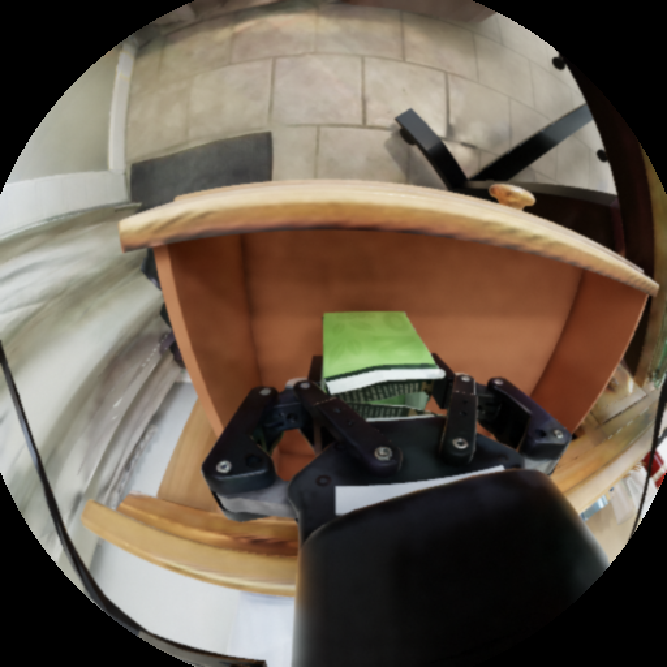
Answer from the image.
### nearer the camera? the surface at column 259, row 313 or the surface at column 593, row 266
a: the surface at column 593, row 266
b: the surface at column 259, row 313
a

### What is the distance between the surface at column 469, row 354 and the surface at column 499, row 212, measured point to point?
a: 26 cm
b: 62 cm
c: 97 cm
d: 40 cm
a

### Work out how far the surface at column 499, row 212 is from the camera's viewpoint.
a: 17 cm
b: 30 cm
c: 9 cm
c

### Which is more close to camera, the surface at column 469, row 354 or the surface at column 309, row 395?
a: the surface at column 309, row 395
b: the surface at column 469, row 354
a

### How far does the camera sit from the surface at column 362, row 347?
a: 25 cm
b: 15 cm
b

